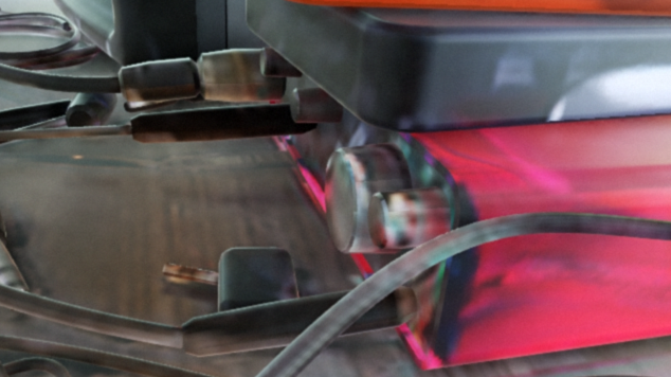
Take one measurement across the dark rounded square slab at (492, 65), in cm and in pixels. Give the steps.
Real size ≈ 2.6 cm
Endpoints: (487, 127), (498, 10)
Size in pixels = √((498 - 487)² + (127 - 10)²) = 118 px
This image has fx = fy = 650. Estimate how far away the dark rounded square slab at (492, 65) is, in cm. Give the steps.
Distance from the camera = focal length × real size / size in pixels = 650 × 2.6 / 118 = 14.3 cm
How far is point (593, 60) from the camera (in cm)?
13.9
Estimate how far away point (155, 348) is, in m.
0.14
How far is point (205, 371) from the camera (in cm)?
13.6
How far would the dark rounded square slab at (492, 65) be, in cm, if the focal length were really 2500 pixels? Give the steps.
Distance from the camera = focal length × real size / size in pixels = 2500 × 2.6 / 118 = 55.1 cm
